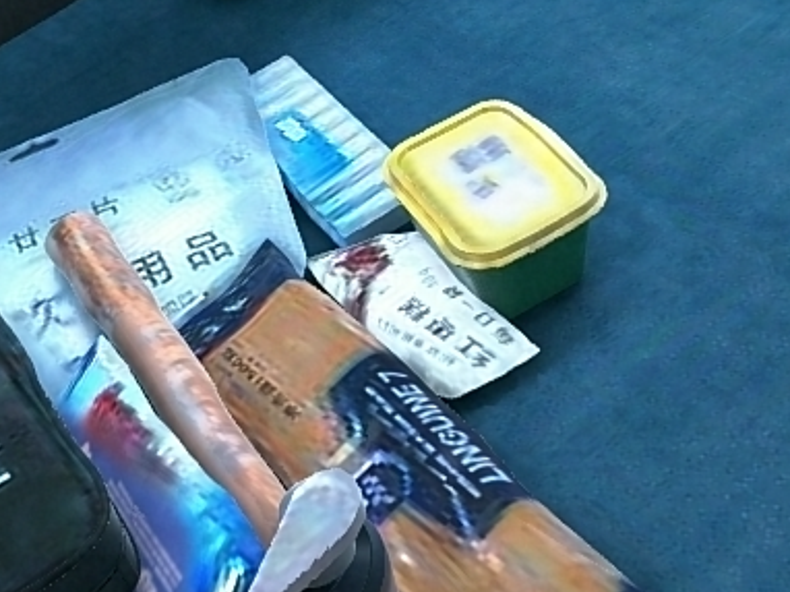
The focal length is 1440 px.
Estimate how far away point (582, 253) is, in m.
0.643
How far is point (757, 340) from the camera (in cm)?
61.9
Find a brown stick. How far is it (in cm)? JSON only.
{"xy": [152, 352], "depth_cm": 63.3}
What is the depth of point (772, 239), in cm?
65.6
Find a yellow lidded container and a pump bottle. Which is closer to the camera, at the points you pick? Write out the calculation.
Yellow lidded container: pixel (532, 199), depth ≈ 62.6 cm
Pump bottle: pixel (344, 564), depth ≈ 44.5 cm
Comparison: 44.5 < 62.6
Answer: pump bottle
